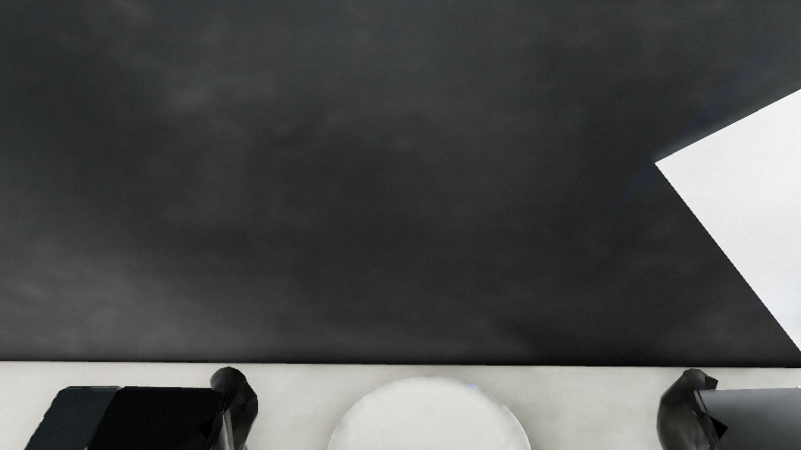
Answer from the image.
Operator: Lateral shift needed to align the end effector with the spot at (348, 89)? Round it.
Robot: 1 centimeter left
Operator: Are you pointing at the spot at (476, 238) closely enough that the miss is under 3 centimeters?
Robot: Yes
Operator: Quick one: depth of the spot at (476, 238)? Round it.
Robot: 10 centimeters
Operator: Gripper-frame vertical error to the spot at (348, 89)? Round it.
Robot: 3 centimeters up
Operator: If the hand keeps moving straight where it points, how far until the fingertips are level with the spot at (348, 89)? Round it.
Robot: 1 centimeter
